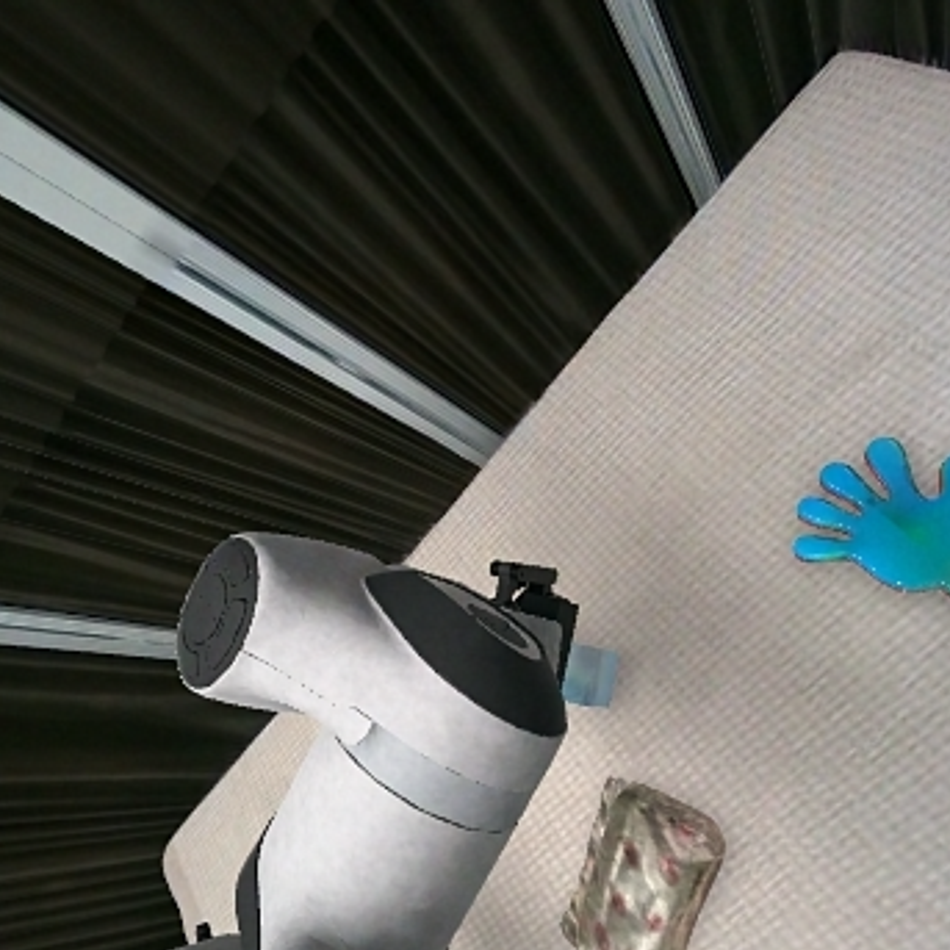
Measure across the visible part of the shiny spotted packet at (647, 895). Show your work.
Real span ≈ 9.8 cm
Opposite edges: (580, 872), (700, 913)
Apparent span = sqrt((700 - 580)^2 + (913 - 872)^2) = 127 px
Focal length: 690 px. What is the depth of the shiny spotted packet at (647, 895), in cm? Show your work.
Distance = focal length * real span / apparent span = 690 * 9.8 / 127 = 53.2 cm
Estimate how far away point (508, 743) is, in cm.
26.1
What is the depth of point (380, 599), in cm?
29.9
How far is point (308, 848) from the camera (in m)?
0.28
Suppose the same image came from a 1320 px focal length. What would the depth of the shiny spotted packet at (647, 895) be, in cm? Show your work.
Distance = focal length * real span / apparent span = 1320 * 9.8 / 127 = 101.9 cm
